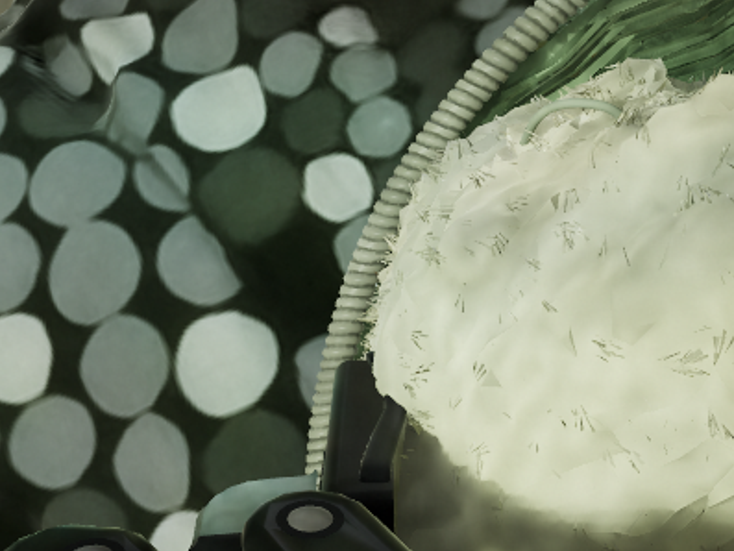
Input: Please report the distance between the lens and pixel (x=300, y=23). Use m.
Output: 0.599 m
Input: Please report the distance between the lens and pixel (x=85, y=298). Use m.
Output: 0.592 m
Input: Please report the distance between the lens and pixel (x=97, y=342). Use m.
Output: 0.589 m
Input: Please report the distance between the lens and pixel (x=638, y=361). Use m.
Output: 0.123 m
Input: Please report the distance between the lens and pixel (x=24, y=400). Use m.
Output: 0.602 m
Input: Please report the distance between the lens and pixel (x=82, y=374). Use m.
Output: 0.590 m
